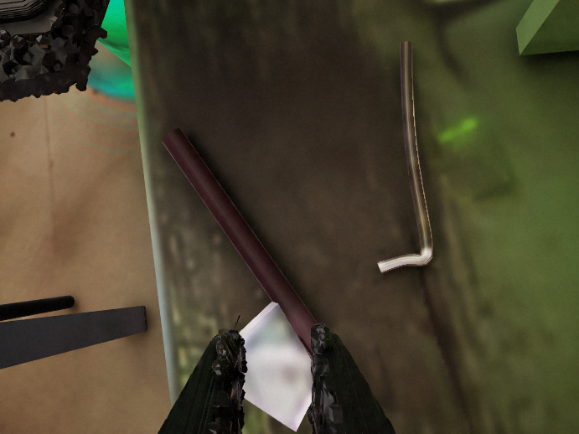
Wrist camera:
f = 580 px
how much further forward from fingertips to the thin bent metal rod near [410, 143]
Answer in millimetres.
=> 90 millimetres
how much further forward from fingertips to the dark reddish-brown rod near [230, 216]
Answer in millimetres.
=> 76 millimetres
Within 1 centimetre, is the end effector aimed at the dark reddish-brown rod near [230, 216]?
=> no
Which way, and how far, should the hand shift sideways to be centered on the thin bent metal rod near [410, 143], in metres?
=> right: 0.043 metres
